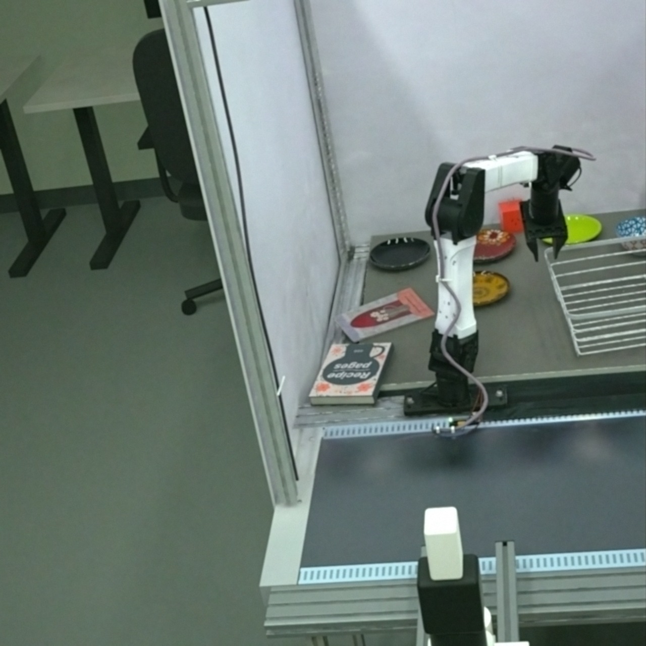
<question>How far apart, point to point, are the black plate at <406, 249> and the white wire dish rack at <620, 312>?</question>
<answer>2.4 ft</answer>
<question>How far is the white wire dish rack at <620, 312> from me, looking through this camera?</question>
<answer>7.9 ft</answer>
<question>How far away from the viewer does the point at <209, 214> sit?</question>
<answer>6.5 ft</answer>
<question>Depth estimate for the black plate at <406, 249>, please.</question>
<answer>9.9 ft</answer>
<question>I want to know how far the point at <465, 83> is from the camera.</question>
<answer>9.6 ft</answer>
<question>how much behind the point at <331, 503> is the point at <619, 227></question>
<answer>2.0 ft</answer>
